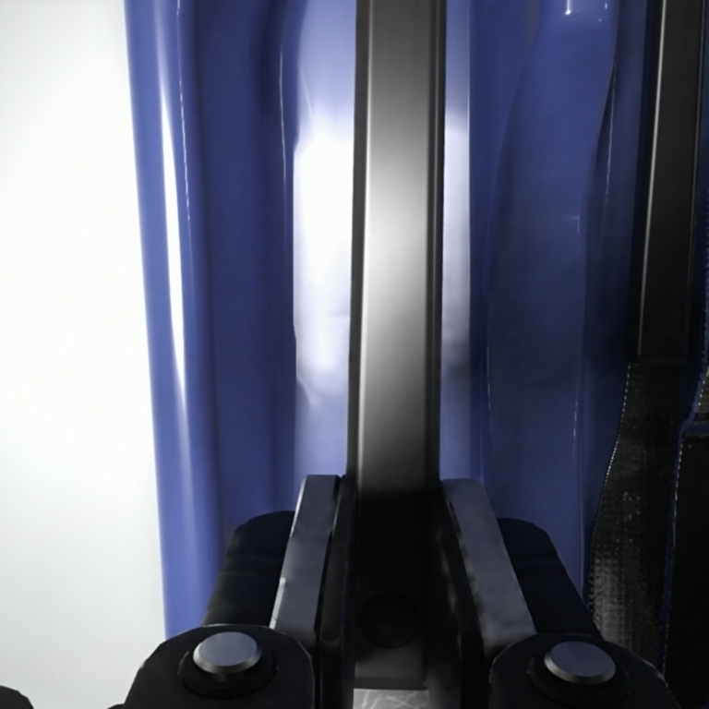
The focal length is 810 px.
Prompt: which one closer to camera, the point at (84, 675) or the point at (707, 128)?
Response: the point at (707, 128)

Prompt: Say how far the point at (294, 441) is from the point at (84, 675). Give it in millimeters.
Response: 87 mm

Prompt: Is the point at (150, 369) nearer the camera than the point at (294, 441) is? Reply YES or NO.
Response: YES

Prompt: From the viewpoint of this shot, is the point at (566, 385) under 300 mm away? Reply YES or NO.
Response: YES

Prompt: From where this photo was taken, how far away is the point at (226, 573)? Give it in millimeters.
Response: 81 mm

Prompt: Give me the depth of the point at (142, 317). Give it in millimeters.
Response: 188 mm

